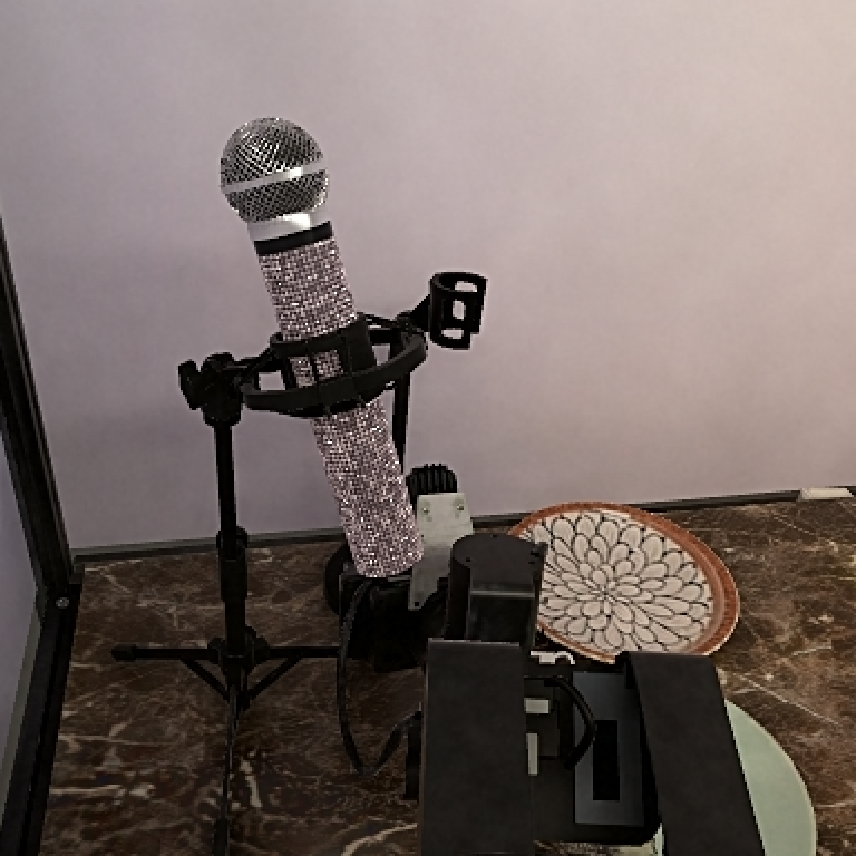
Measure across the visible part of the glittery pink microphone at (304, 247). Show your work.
Real size: about 10.1 cm
Edges: (251, 120), (338, 329)
Size in the image = sqrt((338 - 251)^2 + (329 - 120)^2) = 226 px
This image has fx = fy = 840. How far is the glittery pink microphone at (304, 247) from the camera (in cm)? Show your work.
Distance = focal length * real size / size in the image = 840 * 10.1 / 226 = 37.5 cm
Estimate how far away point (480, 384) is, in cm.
79.4
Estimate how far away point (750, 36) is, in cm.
67.4
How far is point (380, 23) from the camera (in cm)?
60.4
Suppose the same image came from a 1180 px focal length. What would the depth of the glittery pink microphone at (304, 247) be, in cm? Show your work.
Distance = focal length * real size / size in the image = 1180 * 10.1 / 226 = 52.7 cm
